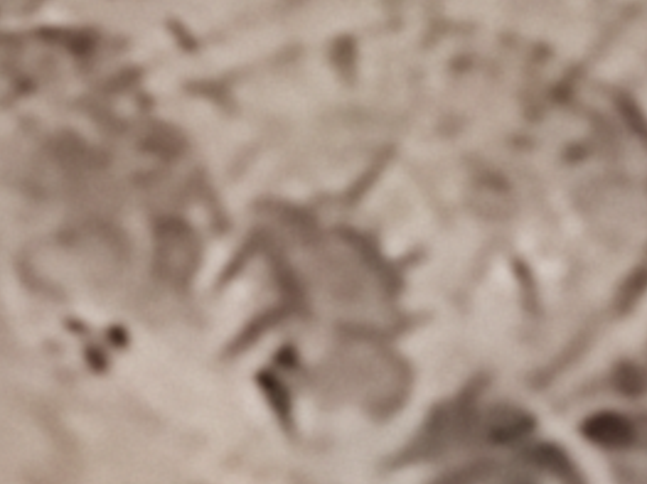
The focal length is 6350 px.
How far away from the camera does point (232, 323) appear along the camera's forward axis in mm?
586

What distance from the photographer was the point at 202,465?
1.894 ft

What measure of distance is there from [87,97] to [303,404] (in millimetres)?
41

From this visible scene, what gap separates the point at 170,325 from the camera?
0.586 meters

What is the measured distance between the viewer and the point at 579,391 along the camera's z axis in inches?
22.88

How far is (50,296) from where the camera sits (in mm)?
589

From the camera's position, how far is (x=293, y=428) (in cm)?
58.0

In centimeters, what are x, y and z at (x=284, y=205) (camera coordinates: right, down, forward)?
(-0.4, -0.3, 59.4)

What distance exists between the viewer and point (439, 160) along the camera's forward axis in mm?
597

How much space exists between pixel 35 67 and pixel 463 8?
41 mm

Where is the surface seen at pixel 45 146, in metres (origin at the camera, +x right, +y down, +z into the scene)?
(-0.026, -0.009, 0.599)

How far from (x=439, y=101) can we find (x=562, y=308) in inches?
1.04

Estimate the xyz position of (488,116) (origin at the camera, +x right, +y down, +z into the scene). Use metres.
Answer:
(0.016, -0.012, 0.600)

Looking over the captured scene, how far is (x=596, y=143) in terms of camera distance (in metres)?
0.597

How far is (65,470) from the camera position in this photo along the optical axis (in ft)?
1.895
